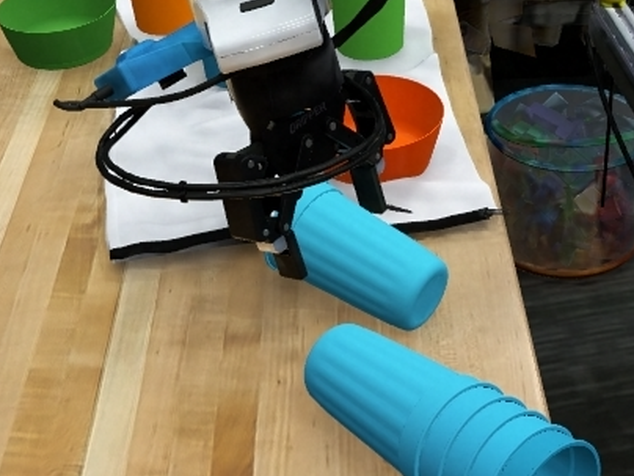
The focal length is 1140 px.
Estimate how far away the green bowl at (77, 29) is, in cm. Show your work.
Actual size ≈ 10.9 cm
Edges: (0, 25), (114, 25)
Size in pixels = 114 − 0 = 114 px
Depth = focal length × actual size / size in pixels = 1140 × 10.9 / 114 = 109.0 cm
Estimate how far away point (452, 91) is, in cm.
103.9
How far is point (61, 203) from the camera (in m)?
0.93
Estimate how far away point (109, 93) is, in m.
0.75
